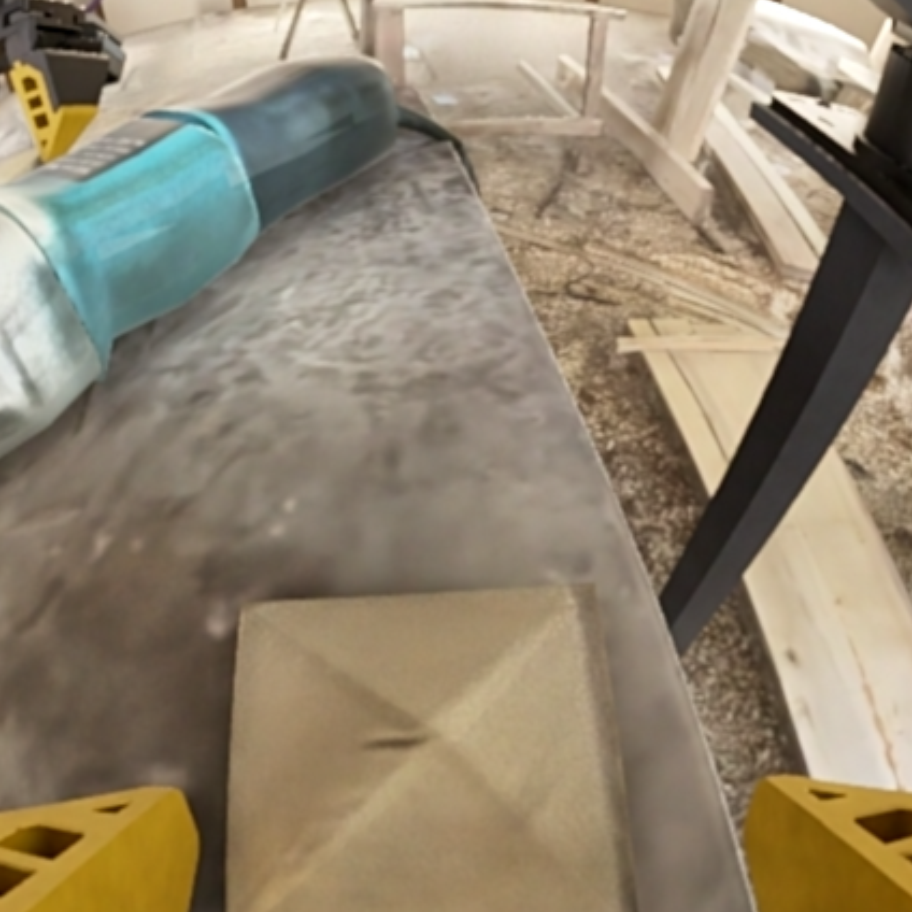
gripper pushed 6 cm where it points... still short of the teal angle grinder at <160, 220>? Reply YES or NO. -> YES
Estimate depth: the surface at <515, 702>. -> 10.5 cm
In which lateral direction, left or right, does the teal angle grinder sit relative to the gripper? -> left
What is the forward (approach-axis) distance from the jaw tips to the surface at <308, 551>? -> 5.5 cm
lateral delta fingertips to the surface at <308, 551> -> 3.5 cm left
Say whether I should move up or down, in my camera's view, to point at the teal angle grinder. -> up
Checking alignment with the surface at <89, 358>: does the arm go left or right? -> left
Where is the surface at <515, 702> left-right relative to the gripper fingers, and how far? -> 0.8 cm right
